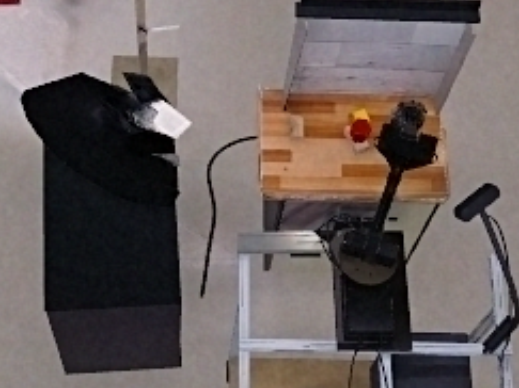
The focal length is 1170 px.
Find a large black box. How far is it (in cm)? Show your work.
Pixel: (101, 237)
Endpoints: (42, 259), (178, 259)
Span in pixels = 178 - 42 = 136 px
Physical span ≈ 28.0 cm
Depth = focal length × physical span / span in pixels = 1170 × 28.0 / 136 = 240.9 cm
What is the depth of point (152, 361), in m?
2.772
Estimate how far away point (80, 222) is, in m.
2.451
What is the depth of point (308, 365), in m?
2.686
